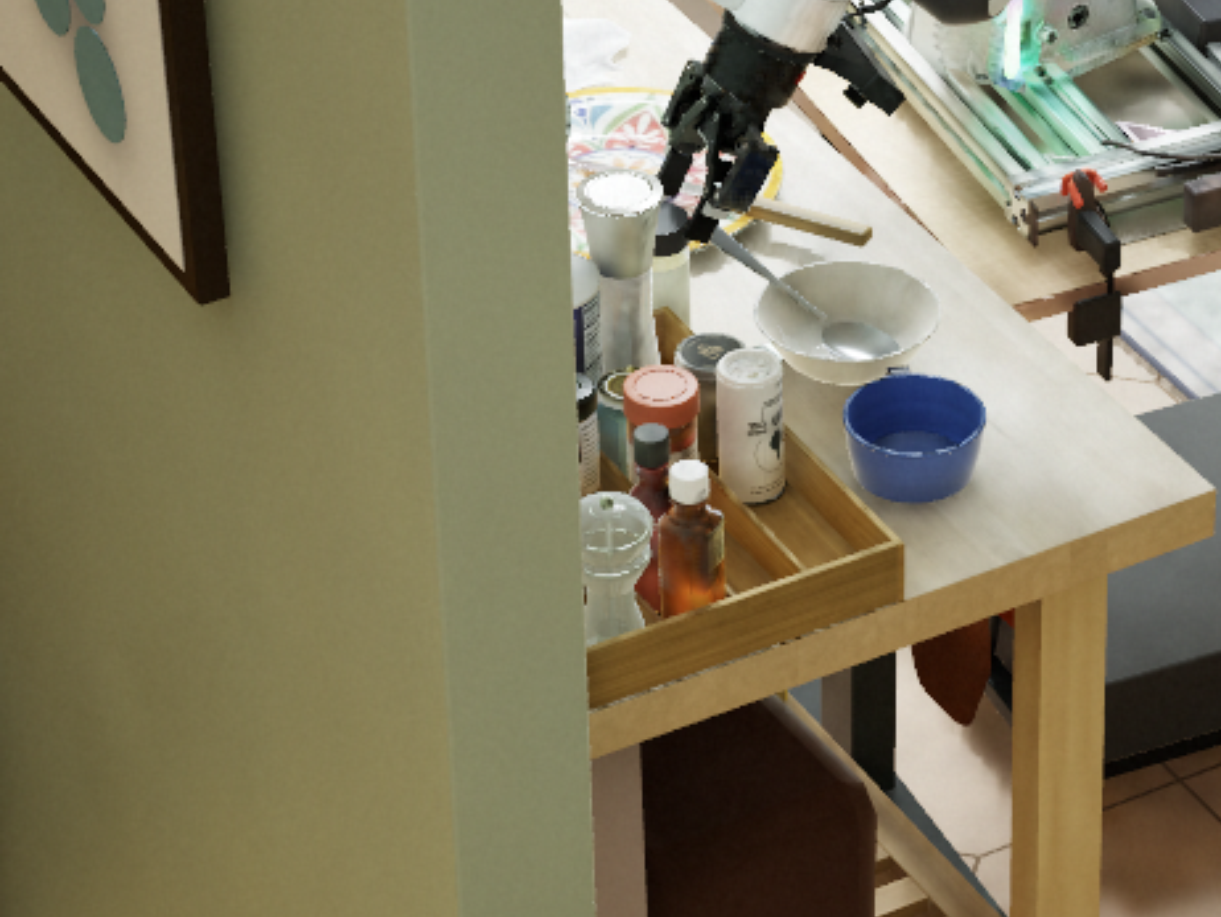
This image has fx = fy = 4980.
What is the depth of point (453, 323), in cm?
324.2
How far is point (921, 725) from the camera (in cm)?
500.5
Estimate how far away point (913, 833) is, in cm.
426.7
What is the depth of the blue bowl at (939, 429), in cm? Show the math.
Real size ≈ 10.2 cm
Edge pixels: (845, 433), (982, 433)
Apparent size = 982 - 845 = 137 px
Distance = focal length · real size / apparent size = 4980 · 10.2 / 137 = 370.8 cm
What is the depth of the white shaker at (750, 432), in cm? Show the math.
Real size ≈ 12.0 cm
Edge pixels: (747, 348), (754, 507)
Apparent size = √((754 - 747)² + (507 - 348)²) = 159 px
Distance = focal length · real size / apparent size = 4980 · 12.0 / 159 = 375.8 cm
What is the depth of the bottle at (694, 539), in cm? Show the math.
Real size ≈ 4.6 cm
Edge pixels: (658, 541), (723, 538)
Apparent size = √((723 - 658)² + (541 - 538)²) = 65 px
Distance = focal length · real size / apparent size = 4980 · 4.6 / 65 = 352.4 cm
